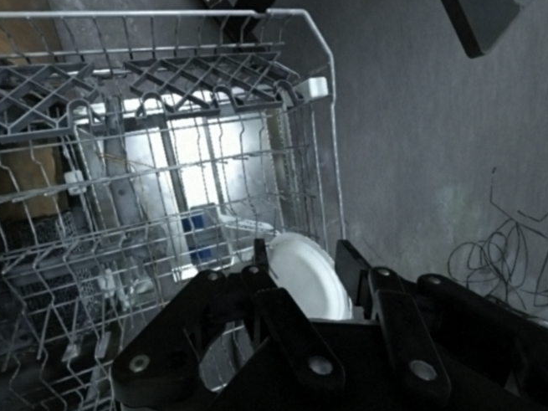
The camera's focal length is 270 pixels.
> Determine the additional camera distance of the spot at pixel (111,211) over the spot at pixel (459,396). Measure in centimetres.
62.1 centimetres
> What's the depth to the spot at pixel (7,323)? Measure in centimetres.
54.0 centimetres
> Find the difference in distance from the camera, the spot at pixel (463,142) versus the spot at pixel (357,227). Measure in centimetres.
20.3 centimetres
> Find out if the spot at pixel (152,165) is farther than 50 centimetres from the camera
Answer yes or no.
Yes
